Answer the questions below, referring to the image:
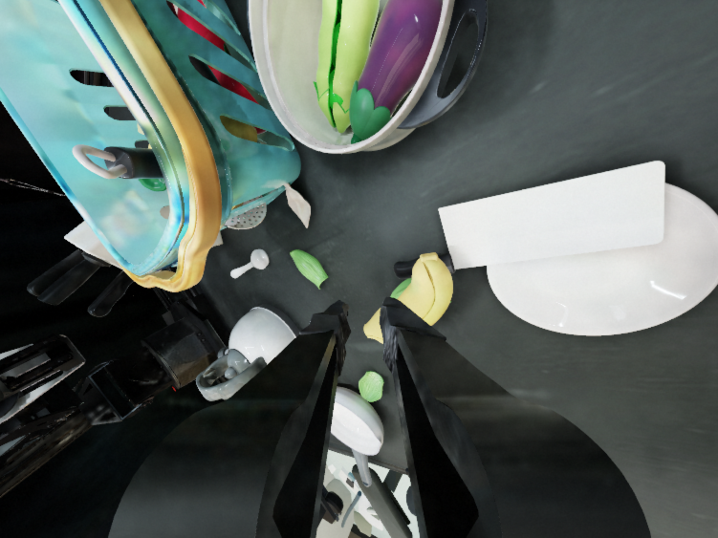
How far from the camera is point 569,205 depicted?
0.394 feet

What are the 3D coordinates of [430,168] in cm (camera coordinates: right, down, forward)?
(5.4, -7.5, 16.3)

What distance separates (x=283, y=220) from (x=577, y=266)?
10.59 inches

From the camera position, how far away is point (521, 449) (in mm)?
31

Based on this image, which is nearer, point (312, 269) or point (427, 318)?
point (427, 318)

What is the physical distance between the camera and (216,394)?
27.1 centimetres

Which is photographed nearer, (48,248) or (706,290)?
(706,290)

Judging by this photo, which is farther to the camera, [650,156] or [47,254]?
[47,254]

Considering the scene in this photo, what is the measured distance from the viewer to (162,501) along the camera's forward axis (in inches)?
1.15

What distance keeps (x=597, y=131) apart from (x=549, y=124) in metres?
0.023

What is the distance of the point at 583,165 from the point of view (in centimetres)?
12.4

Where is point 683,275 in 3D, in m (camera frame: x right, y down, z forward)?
(0.172, 0.004, 0.112)

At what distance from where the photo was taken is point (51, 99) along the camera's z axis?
18.8cm

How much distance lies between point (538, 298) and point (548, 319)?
0.051ft

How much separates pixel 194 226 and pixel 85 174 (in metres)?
0.177

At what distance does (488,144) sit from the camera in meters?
0.141

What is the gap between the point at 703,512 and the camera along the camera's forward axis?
6.29 inches

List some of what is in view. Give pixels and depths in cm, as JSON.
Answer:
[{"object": "kitchen utensil", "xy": [133, 164], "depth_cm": 9.1}, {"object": "toy cleaver", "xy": [609, 220], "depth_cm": 11.4}]
